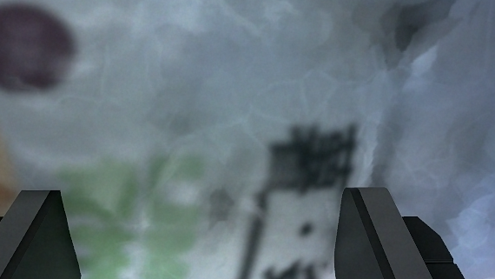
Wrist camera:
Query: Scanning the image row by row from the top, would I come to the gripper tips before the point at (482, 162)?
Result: no
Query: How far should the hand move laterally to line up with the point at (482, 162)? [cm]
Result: right: 5.4 cm
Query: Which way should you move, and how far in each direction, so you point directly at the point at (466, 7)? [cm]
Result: right: 4.5 cm; up: 3.8 cm
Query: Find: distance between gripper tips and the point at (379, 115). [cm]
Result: 4.0 cm
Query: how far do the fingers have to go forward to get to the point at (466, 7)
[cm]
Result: 1.6 cm
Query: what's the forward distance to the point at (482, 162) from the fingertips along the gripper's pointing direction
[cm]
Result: 1.3 cm
